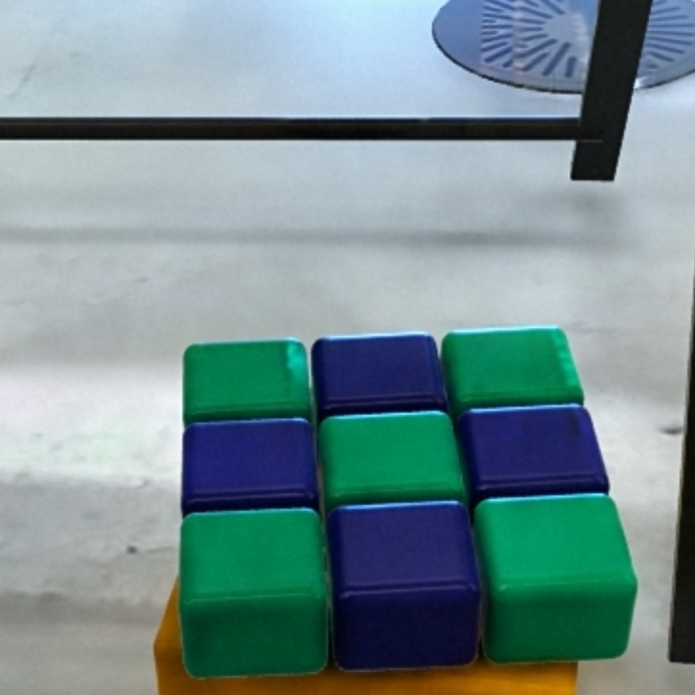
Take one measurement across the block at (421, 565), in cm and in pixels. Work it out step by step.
Real span ≈ 18.3 cm
Endpoints: (179, 541), (636, 587)
Span in pixels = √((636 − 179)² + (587 − 541)²) = 459 px
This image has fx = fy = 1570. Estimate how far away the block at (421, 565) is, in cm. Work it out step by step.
Distance from the camera = focal length × real span / span in pixels = 1570 × 18.3 / 459 = 62.6 cm
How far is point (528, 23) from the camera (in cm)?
131.5
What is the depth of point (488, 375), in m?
0.72
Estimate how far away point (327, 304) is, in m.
1.02
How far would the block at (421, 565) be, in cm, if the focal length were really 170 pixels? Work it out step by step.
Distance from the camera = focal length × real span / span in pixels = 170 × 18.3 / 459 = 6.8 cm
